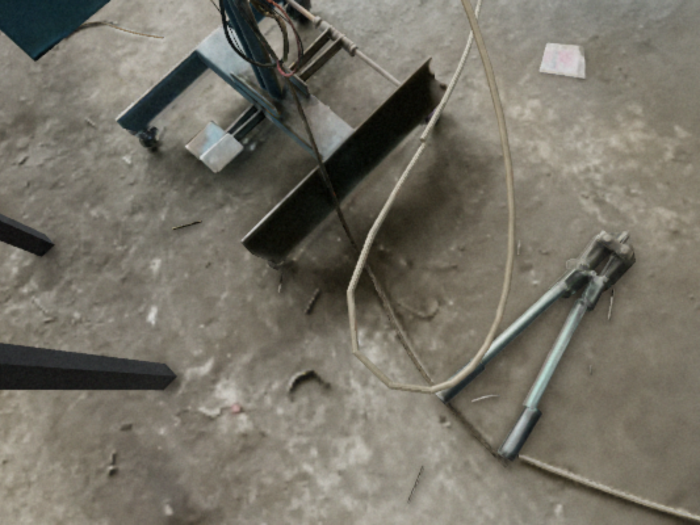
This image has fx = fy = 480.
- the white packet located at (570, 62) vs the thin beige cord located at (360, 357) depth delta: 87.2 cm.
- the bolt cutter located at (568, 286) range from camera: 107.5 cm.
- the surface at (675, 512) distance to camera: 94.9 cm.
- farther from lens, the surface at (87, 383) or the surface at (307, 108): The surface at (307, 108).
- distance from camera to the surface at (183, 82): 117.7 cm.
